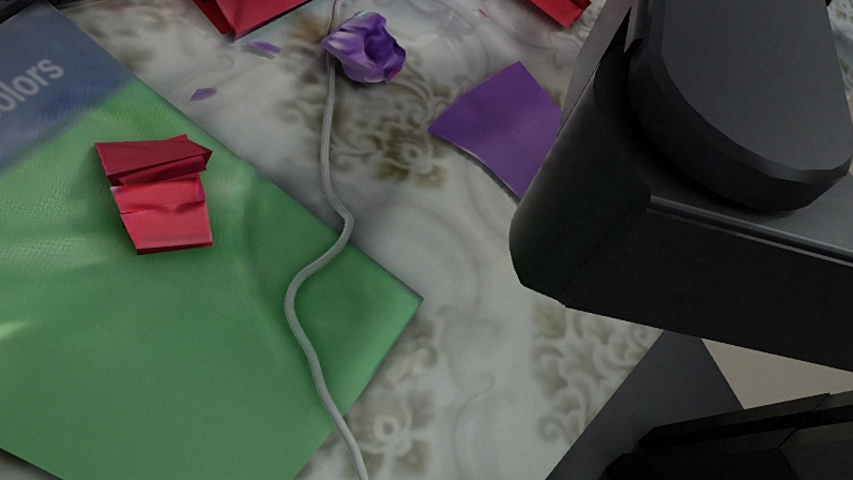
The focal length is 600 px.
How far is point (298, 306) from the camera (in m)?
0.385
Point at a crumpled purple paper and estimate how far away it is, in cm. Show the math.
Pixel: (354, 46)
Edges: (344, 21), (392, 77)
Apparent size = √((392 − 344)² + (77 − 21)²) = 74 px
Real size ≈ 5.6 cm
Distance from the camera = focal length × real size / apparent size = 600 × 5.6 / 74 = 45.4 cm
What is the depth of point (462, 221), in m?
0.480
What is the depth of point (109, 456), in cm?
31.6
